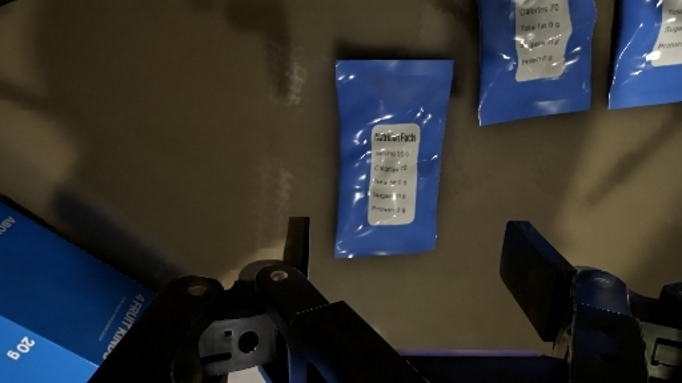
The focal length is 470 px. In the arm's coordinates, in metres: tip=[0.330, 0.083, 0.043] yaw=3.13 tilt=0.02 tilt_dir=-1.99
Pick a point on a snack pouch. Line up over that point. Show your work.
Snack pouch: at (386, 95)
Spot straight below the gripper: (387, 194)
Error right in the image ≈ -0.003 m
Error up in the image ≈ 0.044 m
Image right, in the arm's axes = (cos(yaw), sin(yaw)) = (cos(3.13), sin(3.13)) = (-1.000, 0.012)
Image up, in the arm's axes = (-sin(yaw), cos(yaw)) = (-0.012, -1.000)
Move = error right × image right + error up × image up = -0.003 × (-1.000, 0.012) + 0.044 × (-0.012, -1.000) = (0.002, -0.044) m
Target = tip + move = (0.330, 0.083) + (0.002, -0.044) = (0.332, 0.039) m
Length of the move = √(0.002² + (-0.044)²) = 0.044 m
Lined up before the move (within 0.02 m)? 0.044 ≥ 0.02, so no
